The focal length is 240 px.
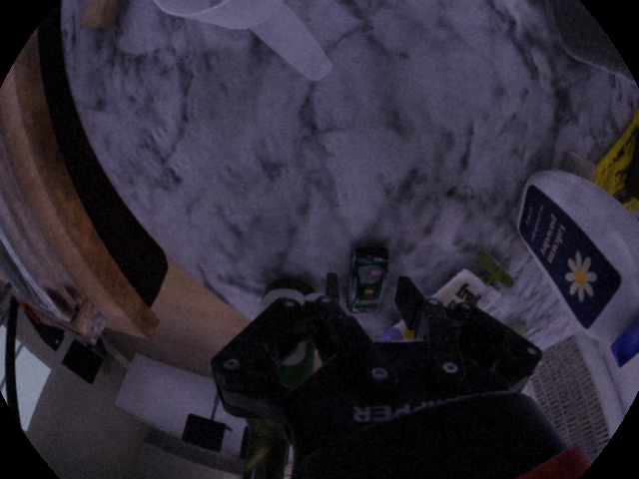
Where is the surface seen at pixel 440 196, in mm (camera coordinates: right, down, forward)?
(78, -28, 141)

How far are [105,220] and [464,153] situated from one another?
30.2 cm

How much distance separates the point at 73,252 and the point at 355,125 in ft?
0.769

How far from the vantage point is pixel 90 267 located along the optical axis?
0.137 meters

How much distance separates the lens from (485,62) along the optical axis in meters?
0.087

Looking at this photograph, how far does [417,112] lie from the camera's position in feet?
0.367

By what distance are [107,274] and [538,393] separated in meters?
1.489

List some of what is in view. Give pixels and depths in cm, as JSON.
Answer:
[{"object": "white bottle", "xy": [593, 239], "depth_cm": 6.5}, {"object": "green toy car", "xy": [373, 276], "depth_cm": 16.3}]

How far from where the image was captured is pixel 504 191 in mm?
133

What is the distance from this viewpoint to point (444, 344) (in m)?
0.078

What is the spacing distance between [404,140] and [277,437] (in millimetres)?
183

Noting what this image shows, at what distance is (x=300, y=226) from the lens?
16.2 cm

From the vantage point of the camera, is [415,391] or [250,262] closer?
[415,391]

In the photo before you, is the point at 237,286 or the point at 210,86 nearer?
the point at 210,86

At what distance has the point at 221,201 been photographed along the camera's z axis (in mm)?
153

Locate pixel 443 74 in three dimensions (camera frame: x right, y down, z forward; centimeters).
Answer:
(6.6, -8.8, 9.6)

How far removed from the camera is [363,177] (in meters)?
0.138

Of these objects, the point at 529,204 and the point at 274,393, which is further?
the point at 529,204
